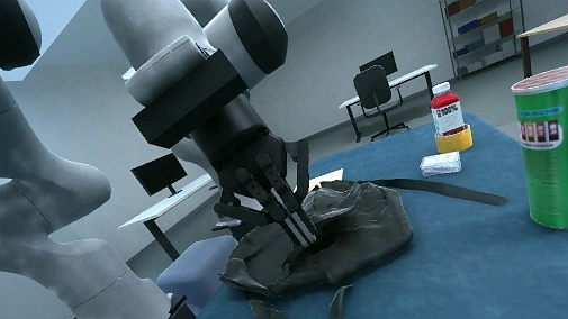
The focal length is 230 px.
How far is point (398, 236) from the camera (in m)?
0.400
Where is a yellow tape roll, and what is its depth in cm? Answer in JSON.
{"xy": [462, 140], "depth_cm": 64.3}
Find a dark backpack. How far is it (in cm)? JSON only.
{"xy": [373, 227], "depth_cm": 45.0}
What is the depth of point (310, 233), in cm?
24.5
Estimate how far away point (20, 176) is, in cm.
36.3
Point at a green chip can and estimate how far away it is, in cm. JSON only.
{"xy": [547, 133], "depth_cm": 28.1}
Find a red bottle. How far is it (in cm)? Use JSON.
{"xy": [445, 124], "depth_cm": 64.4}
